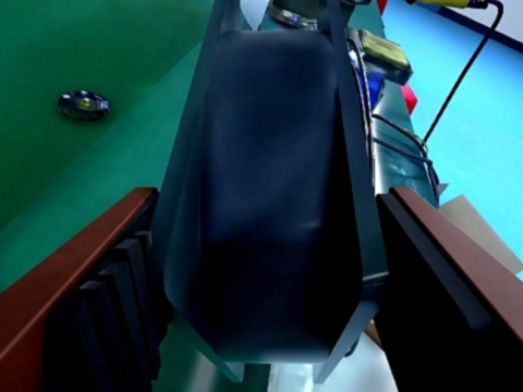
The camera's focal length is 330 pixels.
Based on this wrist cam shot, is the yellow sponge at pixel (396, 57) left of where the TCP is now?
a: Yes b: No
b
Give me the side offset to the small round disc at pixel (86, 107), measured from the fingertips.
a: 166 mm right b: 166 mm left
b
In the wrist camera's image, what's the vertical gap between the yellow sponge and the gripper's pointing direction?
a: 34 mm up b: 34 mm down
a
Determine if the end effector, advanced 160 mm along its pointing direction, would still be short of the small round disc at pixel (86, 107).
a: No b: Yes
b
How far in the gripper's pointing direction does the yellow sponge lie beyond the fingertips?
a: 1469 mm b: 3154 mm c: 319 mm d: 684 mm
c
